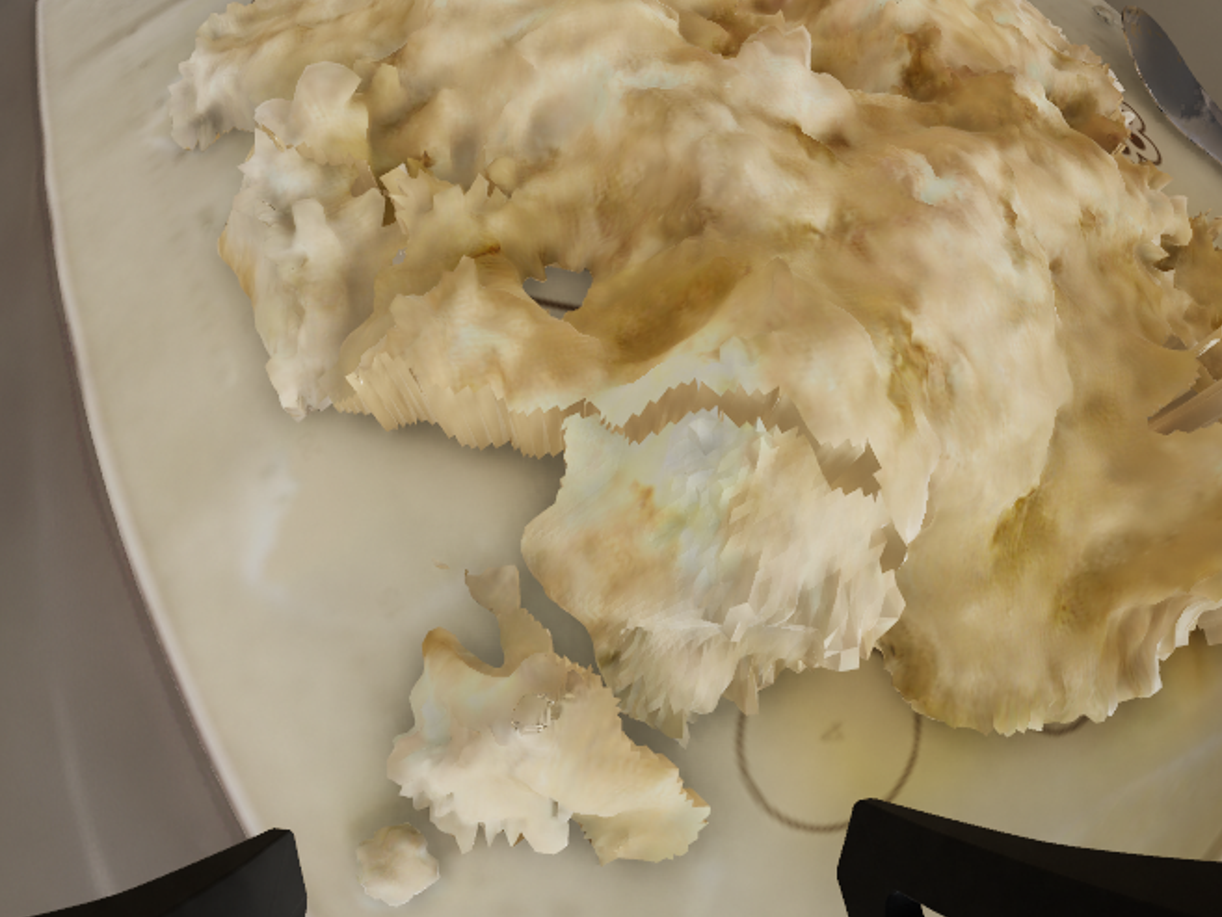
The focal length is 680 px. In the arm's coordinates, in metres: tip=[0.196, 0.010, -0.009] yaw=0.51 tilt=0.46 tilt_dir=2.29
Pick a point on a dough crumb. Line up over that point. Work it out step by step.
Dough crumb: at (391, 863)
Going straight down, the gripper lands at: (585, 810)
Error right in the image ≈ -0.041 m
Error up in the image ≈ -0.014 m
Image right, in the arm's axes = (cos(yaw), sin(yaw)) = (cos(0.51), sin(0.51)) = (0.873, 0.488)
Image up, in the arm's axes = (-sin(yaw), cos(yaw)) = (-0.488, 0.873)
Move = error right × image right + error up × image up = -0.041 × (0.873, 0.488) + (-0.014) × (-0.488, 0.873) = (-0.029, -0.032) m
Target = tip + move = (0.196, 0.010) + (-0.029, -0.032) = (0.167, -0.022) m
Distance to move = √((-0.029)² + (-0.032)²) = 0.043 m
Lined up before moving (within 0.02 m)? 0.043 ≥ 0.02, so no
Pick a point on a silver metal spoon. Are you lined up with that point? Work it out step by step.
Silver metal spoon: at (1159, 84)
Going straight down, the gripper lands at: (585, 810)
Error right in the image ≈ 0.274 m
Error up in the image ≈ 0.255 m
Image right, in the arm's axes = (cos(yaw), sin(yaw)) = (cos(0.51), sin(0.51)) = (0.873, 0.488)
Image up, in the arm's axes = (-sin(yaw), cos(yaw)) = (-0.488, 0.873)
Move = error right × image right + error up × image up = 0.274 × (0.873, 0.488) + 0.255 × (-0.488, 0.873) = (0.115, 0.356) m
Target = tip + move = (0.196, 0.010) + (0.115, 0.356) = (0.311, 0.366) m
Distance to move = √(0.115² + 0.356²) = 0.374 m
Lined up (within 0.02 m)? 0.374 ≥ 0.02, so no
